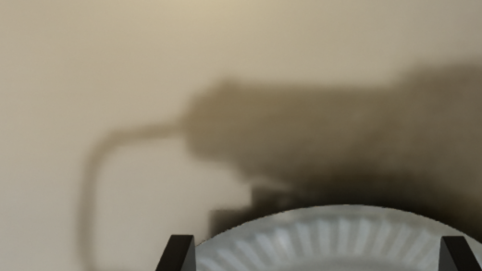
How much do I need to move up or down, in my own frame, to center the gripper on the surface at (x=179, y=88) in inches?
Just 1.2 inches up.
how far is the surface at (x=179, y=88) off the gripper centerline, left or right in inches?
About 2.4 inches left, I think.
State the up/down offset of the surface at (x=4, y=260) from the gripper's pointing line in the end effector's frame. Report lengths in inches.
Should be 2.1 inches down.
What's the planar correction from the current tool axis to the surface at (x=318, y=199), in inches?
The gripper should go 0.1 inches right and 0.9 inches down.
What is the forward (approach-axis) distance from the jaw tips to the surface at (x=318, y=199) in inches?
Approximately 2.9 inches.
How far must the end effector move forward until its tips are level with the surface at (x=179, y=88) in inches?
3.2 inches more.
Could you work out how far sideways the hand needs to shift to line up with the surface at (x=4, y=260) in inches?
5.8 inches left or so.
